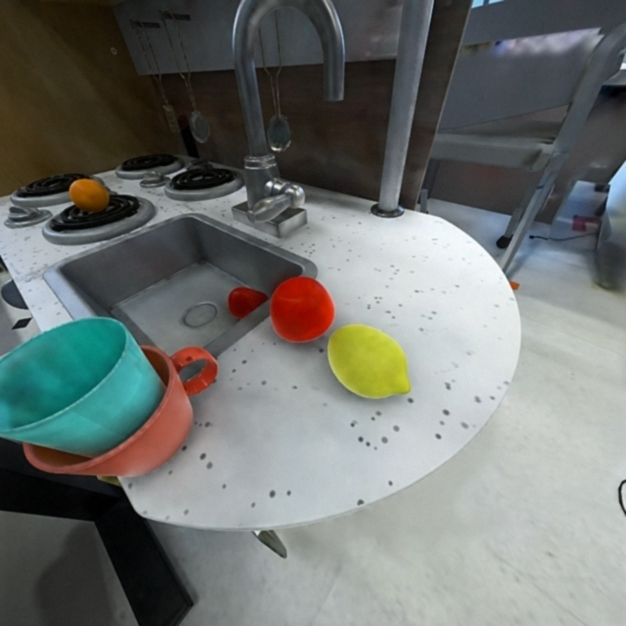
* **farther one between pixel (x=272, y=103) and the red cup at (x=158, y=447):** Pixel (x=272, y=103)
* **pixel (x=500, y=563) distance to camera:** 481 millimeters
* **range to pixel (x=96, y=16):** 434 millimeters
